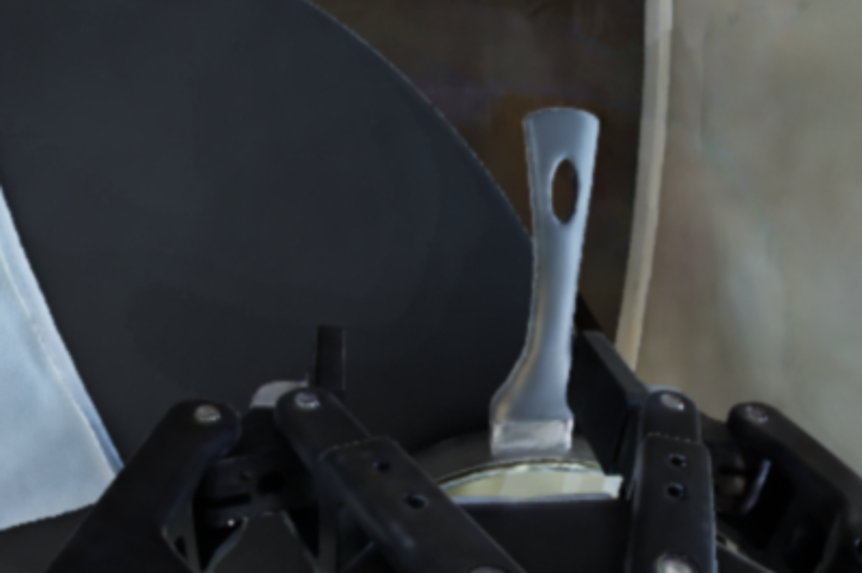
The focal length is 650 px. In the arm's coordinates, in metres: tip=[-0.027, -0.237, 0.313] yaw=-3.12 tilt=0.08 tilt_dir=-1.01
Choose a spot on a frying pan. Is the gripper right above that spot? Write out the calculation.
Frying pan: at (522, 418)
Where the gripper would land: (413, 215)
Error right in the picture ≈ 0.063 m
Error up in the picture ≈ -0.097 m
Picture right, in the arm's axes = (cos(yaw), sin(yaw)) = (cos(-3.12), sin(-3.12)) = (-1.000, -0.022)
Picture up, in the arm's axes = (-sin(yaw), cos(yaw)) = (0.022, -1.000)
Move = error right × picture right + error up × picture up = 0.063 × (-1.000, -0.022) + (-0.097) × (0.022, -1.000) = (-0.065, 0.096) m
Goal = tip + move = (-0.027, -0.237) + (-0.065, 0.096) = (-0.092, -0.141) m
Length of the move = √((-0.065)² + 0.096²) = 0.116 m
Lined up (within 0.02 m)? 0.116 ≥ 0.02, so no
